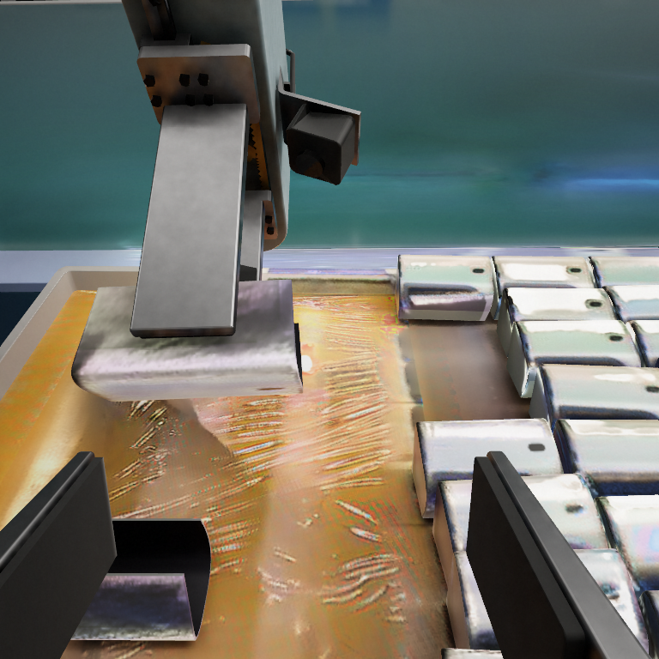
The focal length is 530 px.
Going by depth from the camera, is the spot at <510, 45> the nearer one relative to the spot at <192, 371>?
No.
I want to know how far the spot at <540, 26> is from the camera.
Approximately 127.4 cm.
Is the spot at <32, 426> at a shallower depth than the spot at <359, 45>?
Yes.
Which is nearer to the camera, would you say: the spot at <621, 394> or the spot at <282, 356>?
The spot at <282, 356>.
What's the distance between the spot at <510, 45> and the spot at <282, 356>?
Approximately 119.8 cm.
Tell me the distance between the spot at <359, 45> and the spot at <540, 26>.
Approximately 47.4 cm.
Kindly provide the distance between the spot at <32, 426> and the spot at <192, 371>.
Approximately 21.3 cm.
